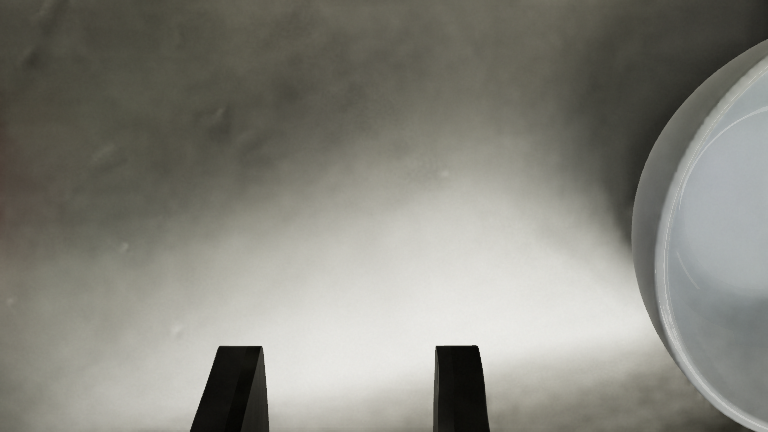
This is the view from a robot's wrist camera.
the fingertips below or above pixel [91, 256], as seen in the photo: below
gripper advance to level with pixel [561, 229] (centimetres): 10.8
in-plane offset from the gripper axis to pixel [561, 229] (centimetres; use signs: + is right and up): (6.1, -1.9)
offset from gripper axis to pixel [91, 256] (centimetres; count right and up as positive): (-7.9, -2.0)
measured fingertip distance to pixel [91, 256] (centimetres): 12.2
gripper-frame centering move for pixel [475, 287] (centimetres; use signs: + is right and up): (3.4, -3.6)
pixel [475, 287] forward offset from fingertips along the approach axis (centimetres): 10.1
